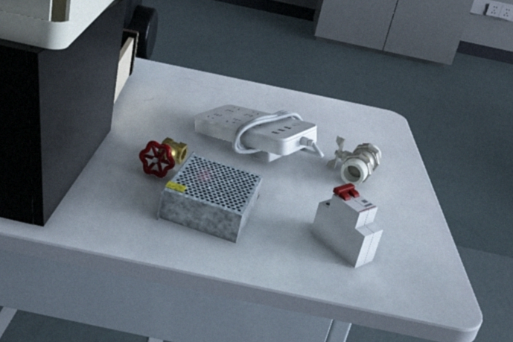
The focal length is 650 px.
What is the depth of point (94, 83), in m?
0.833
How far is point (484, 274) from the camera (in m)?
2.143
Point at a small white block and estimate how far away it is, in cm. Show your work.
Location: (343, 216)
Edge pixels: (322, 201), (377, 245)
Span in pixels = sqrt((377 - 322)^2 + (245 - 201)^2) = 70 px
Physical span: about 8.4 cm
Distance from the camera = focal length * physical span / span in pixels = 650 * 8.4 / 70 = 78.0 cm
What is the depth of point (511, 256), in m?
2.276
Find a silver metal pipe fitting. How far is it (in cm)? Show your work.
Location: (353, 173)
Edge pixels: (334, 154), (375, 169)
Span in pixels = sqrt((375 - 334)^2 + (169 - 154)^2) = 44 px
Physical span: about 6.5 cm
Distance from the camera = focal length * physical span / span in pixels = 650 * 6.5 / 44 = 96.0 cm
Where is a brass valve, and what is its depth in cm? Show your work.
Location: (176, 151)
Edge pixels: (149, 141), (174, 166)
Span in pixels = sqrt((174 - 149)^2 + (166 - 141)^2) = 35 px
Physical span: about 4.7 cm
Distance from the camera = focal length * physical span / span in pixels = 650 * 4.7 / 35 = 87.3 cm
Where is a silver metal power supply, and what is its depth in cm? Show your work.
Location: (192, 205)
Edge pixels: (167, 183), (250, 212)
Span in pixels = sqrt((250 - 167)^2 + (212 - 183)^2) = 88 px
Physical span: about 10.9 cm
Distance from the camera = focal length * physical span / span in pixels = 650 * 10.9 / 88 = 80.5 cm
